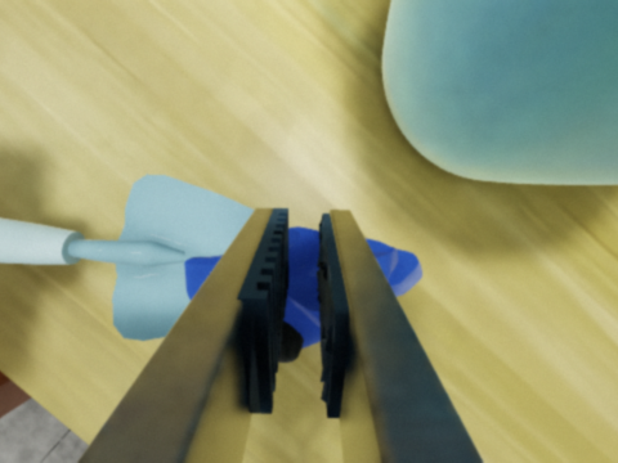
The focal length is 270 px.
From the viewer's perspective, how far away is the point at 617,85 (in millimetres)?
66

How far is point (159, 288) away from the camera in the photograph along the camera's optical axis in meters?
0.124

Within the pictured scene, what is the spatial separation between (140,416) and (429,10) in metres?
0.138

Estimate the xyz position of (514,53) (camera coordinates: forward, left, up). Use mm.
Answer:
(78, -59, 52)

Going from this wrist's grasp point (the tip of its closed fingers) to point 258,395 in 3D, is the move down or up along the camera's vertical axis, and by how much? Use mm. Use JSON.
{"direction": "down", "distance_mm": 22}

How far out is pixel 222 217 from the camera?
12.7cm

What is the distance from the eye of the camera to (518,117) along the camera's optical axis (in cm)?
9.4

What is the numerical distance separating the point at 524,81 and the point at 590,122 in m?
0.022

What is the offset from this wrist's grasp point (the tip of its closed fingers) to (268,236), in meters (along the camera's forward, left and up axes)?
(-0.022, 0.006, 0.004)

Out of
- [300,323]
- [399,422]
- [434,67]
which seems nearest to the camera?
[399,422]

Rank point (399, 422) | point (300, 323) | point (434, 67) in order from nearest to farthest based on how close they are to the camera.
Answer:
point (399, 422) → point (300, 323) → point (434, 67)

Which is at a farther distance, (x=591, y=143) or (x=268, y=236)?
(x=591, y=143)

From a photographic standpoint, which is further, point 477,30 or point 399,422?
point 477,30

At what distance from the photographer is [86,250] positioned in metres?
0.109

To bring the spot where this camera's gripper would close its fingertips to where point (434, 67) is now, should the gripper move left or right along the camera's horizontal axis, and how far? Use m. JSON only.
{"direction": "right", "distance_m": 0.054}

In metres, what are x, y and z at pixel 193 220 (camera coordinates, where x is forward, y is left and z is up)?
(0.126, 0.055, 0.005)

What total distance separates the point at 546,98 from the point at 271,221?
9.0 cm

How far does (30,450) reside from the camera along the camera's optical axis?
95.7cm

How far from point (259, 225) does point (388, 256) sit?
0.060 metres

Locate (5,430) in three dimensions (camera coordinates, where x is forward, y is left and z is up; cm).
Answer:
(95.3, 109.7, -71.9)

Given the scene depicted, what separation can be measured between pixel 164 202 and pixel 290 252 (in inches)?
2.68

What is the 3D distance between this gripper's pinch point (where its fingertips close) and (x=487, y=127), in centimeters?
9.4

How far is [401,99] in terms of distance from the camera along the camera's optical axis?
0.160 m

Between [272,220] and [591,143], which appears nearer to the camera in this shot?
[272,220]

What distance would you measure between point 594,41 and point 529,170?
0.233 feet

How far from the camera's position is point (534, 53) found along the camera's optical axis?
74 mm

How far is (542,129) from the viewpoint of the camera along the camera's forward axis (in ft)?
0.300
